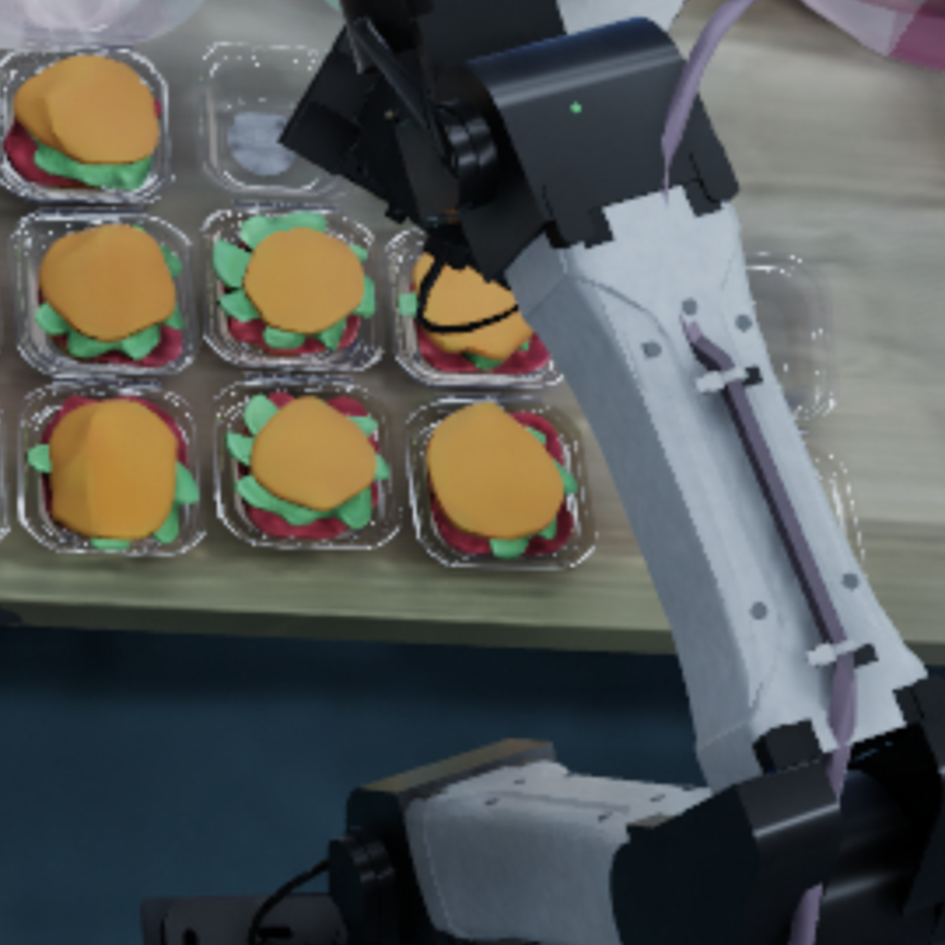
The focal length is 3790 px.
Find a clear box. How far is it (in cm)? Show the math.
Pixel: (572, 463)
Edges: (410, 483), (587, 483)
Size in pixels = 587 − 410 = 177 px
Real size ≈ 7.9 cm
Depth = focal length × real size ÷ size in pixels = 3790 × 7.9 ÷ 177 = 169.2 cm
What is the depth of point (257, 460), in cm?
160.9
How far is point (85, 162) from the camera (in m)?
1.66
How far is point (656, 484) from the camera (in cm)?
115.8
